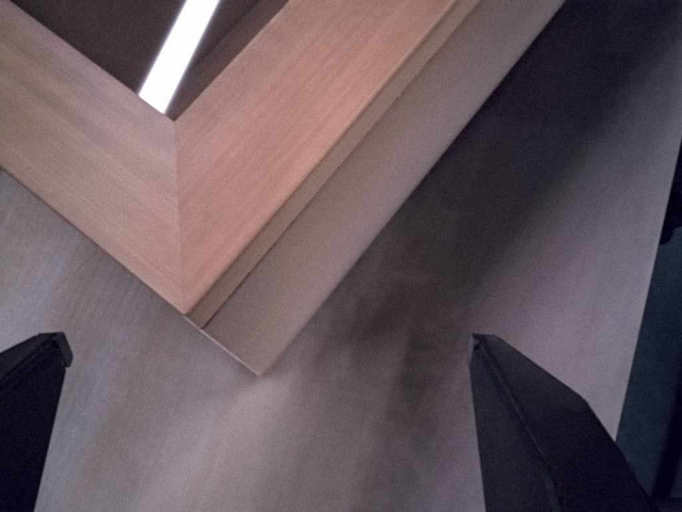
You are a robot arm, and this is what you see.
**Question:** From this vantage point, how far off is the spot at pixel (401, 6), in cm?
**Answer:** approx. 11 centimeters

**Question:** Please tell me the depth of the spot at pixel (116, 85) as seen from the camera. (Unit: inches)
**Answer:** approx. 4 inches

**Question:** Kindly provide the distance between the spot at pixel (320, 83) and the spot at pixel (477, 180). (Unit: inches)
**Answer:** approx. 4 inches

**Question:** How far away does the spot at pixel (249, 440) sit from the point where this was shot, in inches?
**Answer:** approx. 7 inches

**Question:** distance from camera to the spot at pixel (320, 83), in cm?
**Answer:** approx. 11 centimeters

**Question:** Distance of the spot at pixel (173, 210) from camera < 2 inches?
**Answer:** no

